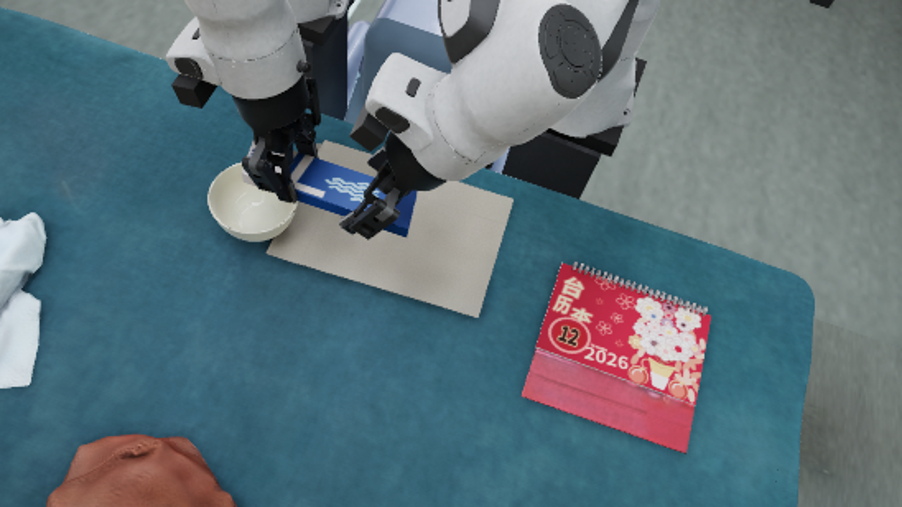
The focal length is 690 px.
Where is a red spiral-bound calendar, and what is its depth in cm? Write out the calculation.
Pixel: (581, 364)
Edge pixels: (541, 328), (699, 380)
Span in the image = sqrt((699 - 541)^2 + (380 - 328)^2) = 166 px
Real span: about 21.7 cm
Depth = focal length * real span / span in the image = 690 * 21.7 / 166 = 90.2 cm
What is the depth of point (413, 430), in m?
0.850
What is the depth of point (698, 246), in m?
1.024
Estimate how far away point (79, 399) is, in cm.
82.6
